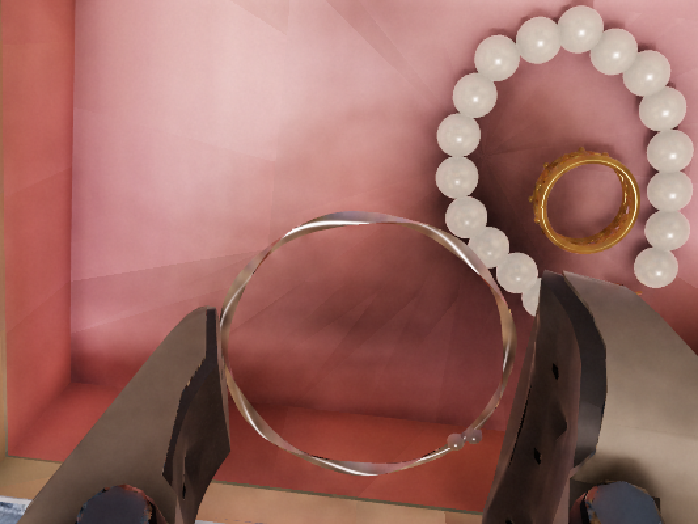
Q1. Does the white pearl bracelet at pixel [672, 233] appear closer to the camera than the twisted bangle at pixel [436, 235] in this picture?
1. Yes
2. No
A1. 2. No

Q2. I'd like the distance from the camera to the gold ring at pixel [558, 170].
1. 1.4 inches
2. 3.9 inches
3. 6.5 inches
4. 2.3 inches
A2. 3. 6.5 inches

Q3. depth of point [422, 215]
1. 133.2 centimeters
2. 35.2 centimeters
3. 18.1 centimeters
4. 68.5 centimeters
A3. 3. 18.1 centimeters

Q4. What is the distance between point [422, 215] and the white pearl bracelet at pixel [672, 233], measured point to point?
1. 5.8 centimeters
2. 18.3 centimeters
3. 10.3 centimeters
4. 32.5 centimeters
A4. 1. 5.8 centimeters

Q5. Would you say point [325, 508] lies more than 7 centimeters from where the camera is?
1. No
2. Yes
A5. 2. Yes

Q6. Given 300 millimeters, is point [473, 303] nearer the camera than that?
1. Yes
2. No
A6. 1. Yes

